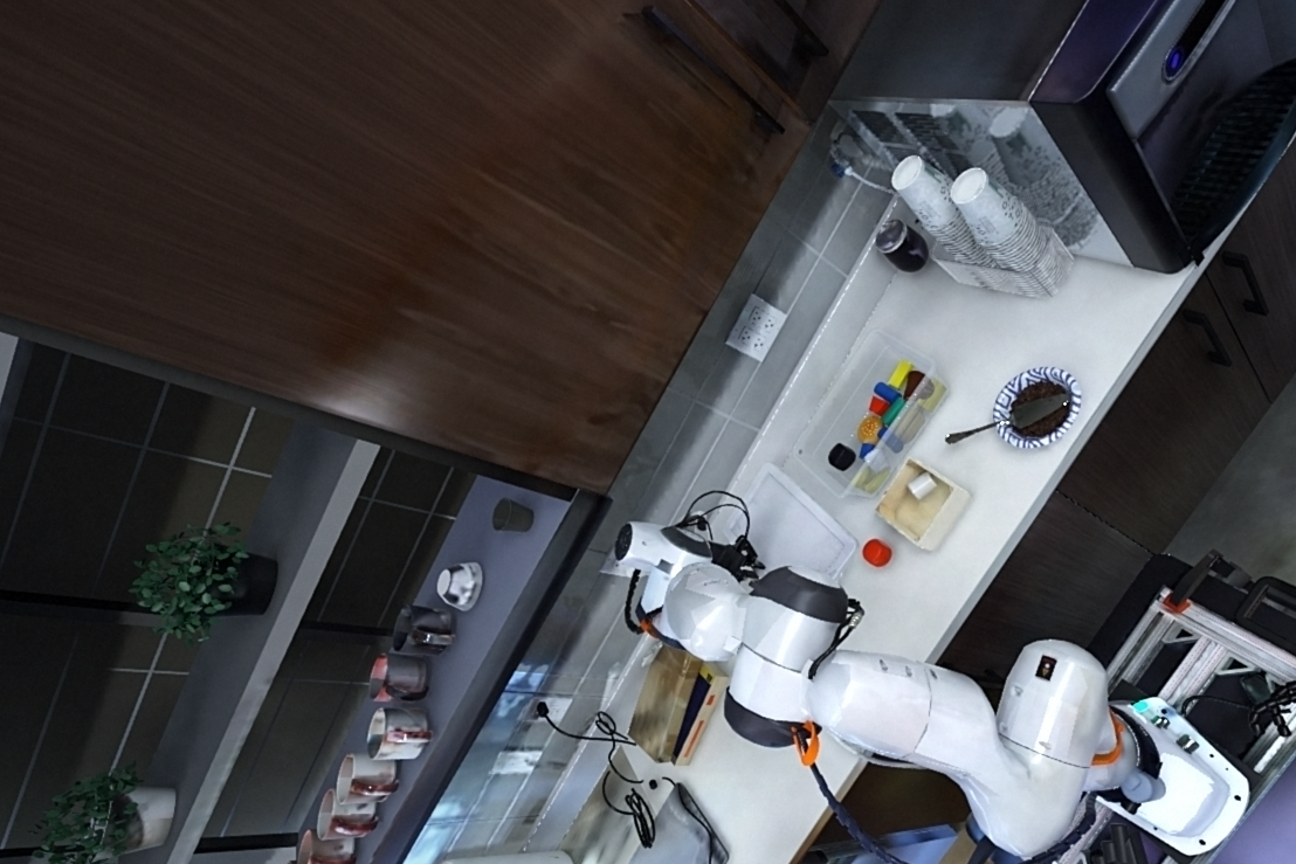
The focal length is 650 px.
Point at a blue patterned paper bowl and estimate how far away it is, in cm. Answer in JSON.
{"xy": [1067, 416], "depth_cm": 113.6}
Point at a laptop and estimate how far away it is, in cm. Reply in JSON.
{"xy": [677, 830], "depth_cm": 155.4}
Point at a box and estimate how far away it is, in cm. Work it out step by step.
Pixel: (715, 678)
Endpoints: (673, 764), (718, 666)
Span in the image = √((718 − 673)² + (764 − 666)²) = 108 px
Real span ≈ 25.6 cm
Depth = focal length × real span ÷ span in the image = 650 × 25.6 ÷ 108 = 154.1 cm
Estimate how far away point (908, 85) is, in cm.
101.0
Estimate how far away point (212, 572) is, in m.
0.841
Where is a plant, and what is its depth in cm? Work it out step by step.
Pixel: (243, 572)
Endpoints: (184, 631), (222, 542)
Span in the image = √((222 − 184)² + (631 − 542)²) = 97 px
Real span ≈ 13.2 cm
Depth = focal length × real span ÷ span in the image = 650 × 13.2 ÷ 97 = 88.5 cm
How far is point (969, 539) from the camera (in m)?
1.229
